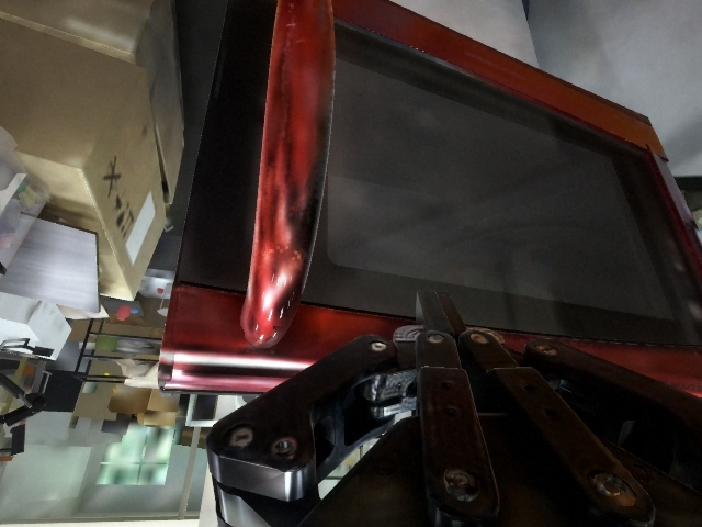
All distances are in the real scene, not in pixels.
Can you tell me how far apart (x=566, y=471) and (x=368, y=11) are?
0.27 m

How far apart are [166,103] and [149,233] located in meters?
0.45

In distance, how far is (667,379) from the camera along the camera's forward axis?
225mm

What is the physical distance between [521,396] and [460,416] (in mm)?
18

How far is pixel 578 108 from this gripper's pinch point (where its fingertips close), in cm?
26.0

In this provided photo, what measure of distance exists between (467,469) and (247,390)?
9.7 centimetres

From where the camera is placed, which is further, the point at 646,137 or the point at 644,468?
the point at 646,137

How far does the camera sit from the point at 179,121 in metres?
1.64

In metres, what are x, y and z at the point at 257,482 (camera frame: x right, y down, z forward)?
(-0.018, 0.042, 0.077)

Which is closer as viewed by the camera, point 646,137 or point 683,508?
point 683,508

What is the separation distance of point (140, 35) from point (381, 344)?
1.24 m

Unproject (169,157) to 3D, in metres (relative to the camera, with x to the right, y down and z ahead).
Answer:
(-0.683, -0.398, 1.502)

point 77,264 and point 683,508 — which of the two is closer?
point 683,508

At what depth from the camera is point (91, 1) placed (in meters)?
1.03

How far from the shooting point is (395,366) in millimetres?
115

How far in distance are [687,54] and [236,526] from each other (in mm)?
1036

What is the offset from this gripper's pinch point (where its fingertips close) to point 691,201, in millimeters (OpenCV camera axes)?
(630, -143, 610)

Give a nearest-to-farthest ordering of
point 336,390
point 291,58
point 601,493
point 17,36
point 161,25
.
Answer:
point 601,493, point 336,390, point 291,58, point 17,36, point 161,25

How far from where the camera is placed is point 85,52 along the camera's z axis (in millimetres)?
979

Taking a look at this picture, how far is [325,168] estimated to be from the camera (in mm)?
141

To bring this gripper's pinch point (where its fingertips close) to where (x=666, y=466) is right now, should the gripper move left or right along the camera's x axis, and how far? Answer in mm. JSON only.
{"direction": "right", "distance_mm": 46}

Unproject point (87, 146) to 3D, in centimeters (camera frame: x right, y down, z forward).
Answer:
(-56.8, -25.2, 86.0)

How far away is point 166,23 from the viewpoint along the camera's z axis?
1.26 metres

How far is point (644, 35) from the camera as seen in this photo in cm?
82.7

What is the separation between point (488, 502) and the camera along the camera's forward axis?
0.06 m

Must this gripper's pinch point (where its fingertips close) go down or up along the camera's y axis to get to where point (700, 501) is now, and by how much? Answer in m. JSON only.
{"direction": "down", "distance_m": 0.021}

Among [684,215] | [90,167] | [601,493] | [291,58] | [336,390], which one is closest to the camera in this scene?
[601,493]
